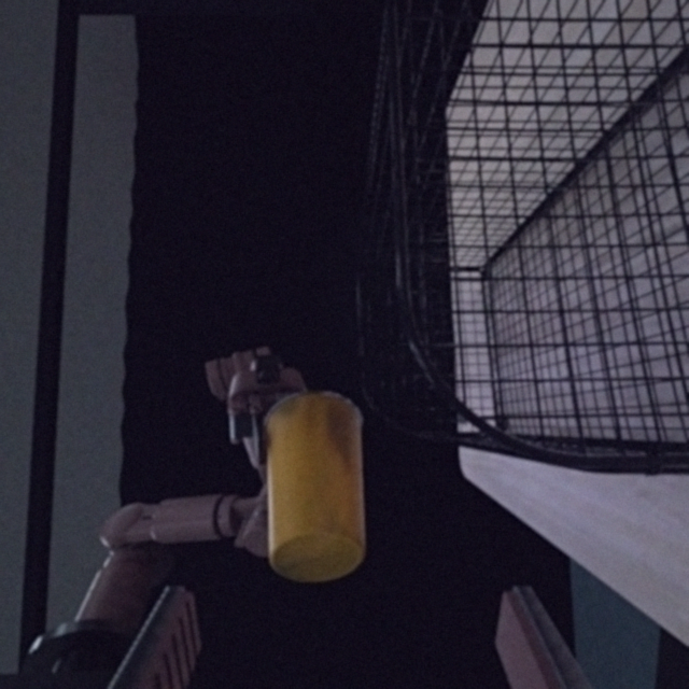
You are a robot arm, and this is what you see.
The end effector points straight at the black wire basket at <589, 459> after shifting 3.1 inches right and 1.1 inches up.
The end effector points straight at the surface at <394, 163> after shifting 0.7 inches right and 4.9 inches up.
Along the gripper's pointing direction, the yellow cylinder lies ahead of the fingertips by 4.8 inches.
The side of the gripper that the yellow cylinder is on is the left.
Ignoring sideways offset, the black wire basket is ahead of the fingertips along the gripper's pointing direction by 0.7 inches.
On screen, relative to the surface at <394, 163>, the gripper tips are lower.
